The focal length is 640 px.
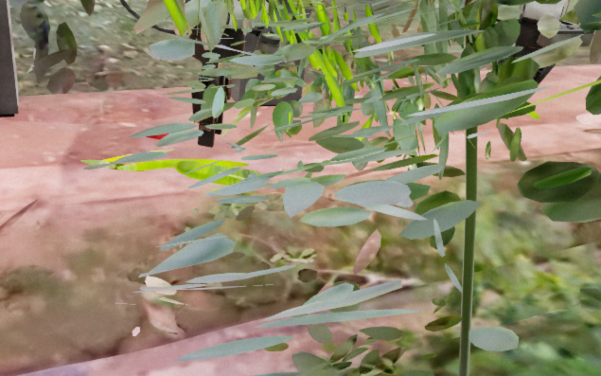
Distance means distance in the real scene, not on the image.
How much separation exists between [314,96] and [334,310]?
213mm

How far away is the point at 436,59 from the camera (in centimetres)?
41.0

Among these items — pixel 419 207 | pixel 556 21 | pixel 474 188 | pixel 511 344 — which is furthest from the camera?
pixel 556 21

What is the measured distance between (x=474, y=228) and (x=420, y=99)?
191 millimetres

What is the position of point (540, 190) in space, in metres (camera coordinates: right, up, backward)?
(0.185, -0.002, -0.495)

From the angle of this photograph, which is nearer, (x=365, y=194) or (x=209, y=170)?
(x=365, y=194)

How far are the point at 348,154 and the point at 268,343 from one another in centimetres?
11.2

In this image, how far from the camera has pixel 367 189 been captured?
1.025ft

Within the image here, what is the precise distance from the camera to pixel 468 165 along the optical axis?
649 mm

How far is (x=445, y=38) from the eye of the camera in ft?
1.017

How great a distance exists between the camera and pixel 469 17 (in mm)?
562

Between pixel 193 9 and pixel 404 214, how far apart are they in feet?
1.414

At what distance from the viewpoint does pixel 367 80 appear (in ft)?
1.978

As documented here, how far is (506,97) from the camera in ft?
0.706

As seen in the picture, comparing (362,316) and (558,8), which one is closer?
(362,316)

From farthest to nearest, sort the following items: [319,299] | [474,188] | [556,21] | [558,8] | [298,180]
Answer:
[558,8]
[556,21]
[474,188]
[298,180]
[319,299]

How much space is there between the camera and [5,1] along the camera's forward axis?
100.9cm

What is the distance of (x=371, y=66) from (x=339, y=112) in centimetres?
24.7

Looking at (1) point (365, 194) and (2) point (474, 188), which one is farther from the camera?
(2) point (474, 188)

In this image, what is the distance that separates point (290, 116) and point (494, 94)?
0.692 ft

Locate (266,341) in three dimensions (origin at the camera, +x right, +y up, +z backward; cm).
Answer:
(-1.9, -8.4, -35.3)

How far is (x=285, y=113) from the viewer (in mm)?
560

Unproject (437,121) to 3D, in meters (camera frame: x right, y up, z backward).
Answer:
(0.082, 0.040, -0.386)
